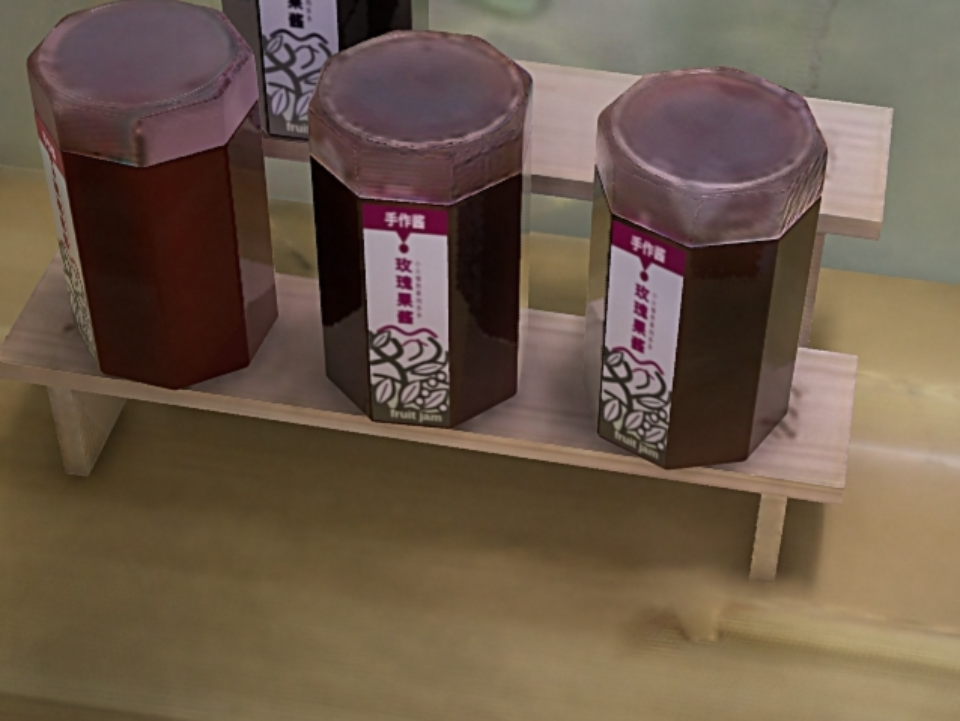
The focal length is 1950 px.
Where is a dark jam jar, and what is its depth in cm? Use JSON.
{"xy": [732, 328], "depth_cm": 60.0}
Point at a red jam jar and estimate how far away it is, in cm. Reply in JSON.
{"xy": [157, 309], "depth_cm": 63.3}
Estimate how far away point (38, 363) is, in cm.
66.7
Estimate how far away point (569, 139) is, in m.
0.67
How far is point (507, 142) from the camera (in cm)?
58.5
